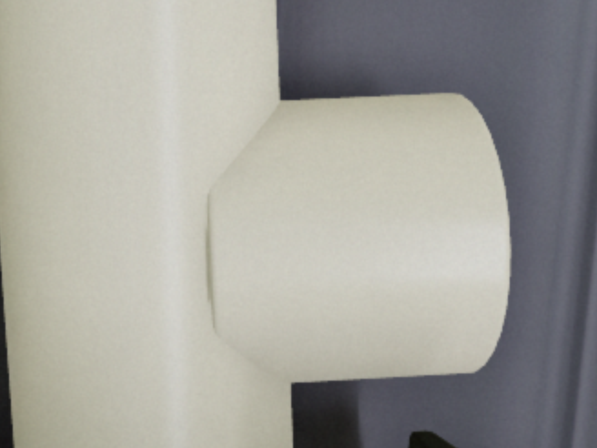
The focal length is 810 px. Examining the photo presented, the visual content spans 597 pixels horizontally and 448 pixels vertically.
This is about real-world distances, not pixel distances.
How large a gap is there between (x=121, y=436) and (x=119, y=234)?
0.023 m

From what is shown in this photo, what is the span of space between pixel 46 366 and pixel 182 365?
1.6cm

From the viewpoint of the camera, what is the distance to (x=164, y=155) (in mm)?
86

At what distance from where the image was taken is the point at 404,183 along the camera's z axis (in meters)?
0.092

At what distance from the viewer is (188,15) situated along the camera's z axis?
8.6cm

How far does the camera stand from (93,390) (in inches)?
3.47

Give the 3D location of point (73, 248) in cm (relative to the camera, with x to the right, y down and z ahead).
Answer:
(-2.5, 0.3, 8.7)

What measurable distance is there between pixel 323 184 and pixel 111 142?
0.024 meters

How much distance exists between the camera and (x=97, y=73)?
84 mm

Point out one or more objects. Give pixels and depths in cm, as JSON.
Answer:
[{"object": "cream pipe assembly", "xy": [146, 299], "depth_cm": 8.7}]

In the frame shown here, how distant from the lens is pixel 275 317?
9.1cm

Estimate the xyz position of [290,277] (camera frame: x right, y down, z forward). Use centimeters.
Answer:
(-0.1, 0.6, 8.9)

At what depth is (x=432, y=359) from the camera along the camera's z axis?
0.324ft

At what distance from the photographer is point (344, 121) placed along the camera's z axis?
0.096 m

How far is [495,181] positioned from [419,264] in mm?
13
